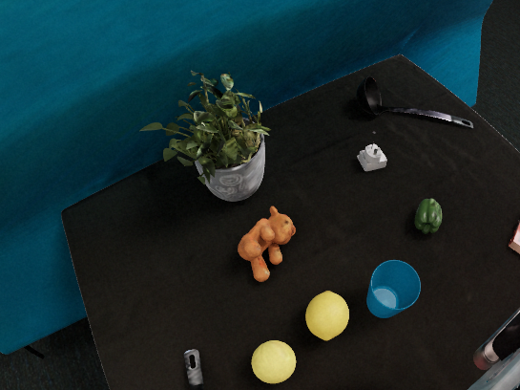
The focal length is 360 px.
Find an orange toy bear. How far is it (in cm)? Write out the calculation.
Location: (260, 237)
Edges: (251, 263), (288, 216)
Span in pixels = √((288 - 251)² + (263 - 216)²) = 60 px
Actual span ≈ 10.2 cm
Distance from the camera = focal length × actual span / span in pixels = 360 × 10.2 / 60 = 61.2 cm
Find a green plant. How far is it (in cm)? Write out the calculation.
Location: (240, 174)
Edges: (178, 100), (263, 174)
Span in pixels = √((263 - 178)² + (174 - 100)²) = 113 px
Actual span ≈ 19.6 cm
Distance from the camera = focal length × actual span / span in pixels = 360 × 19.6 / 113 = 62.4 cm
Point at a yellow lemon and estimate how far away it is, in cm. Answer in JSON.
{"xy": [318, 316], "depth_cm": 49.2}
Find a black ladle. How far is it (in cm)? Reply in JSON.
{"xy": [368, 94], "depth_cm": 78.2}
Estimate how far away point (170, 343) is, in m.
0.566
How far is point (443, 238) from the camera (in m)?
0.581
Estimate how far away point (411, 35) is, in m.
0.869
